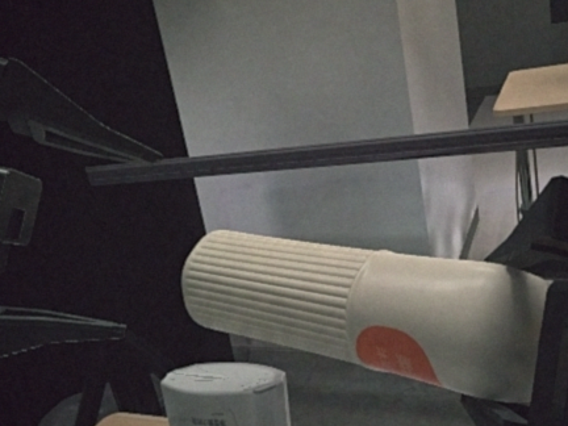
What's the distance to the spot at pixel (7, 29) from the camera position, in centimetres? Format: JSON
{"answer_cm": 135.7}

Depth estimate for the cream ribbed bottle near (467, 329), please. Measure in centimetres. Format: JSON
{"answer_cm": 21.7}

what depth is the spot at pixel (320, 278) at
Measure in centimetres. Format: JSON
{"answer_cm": 26.7}

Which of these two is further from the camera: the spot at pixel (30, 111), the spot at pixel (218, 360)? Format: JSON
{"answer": "spot at pixel (218, 360)"}

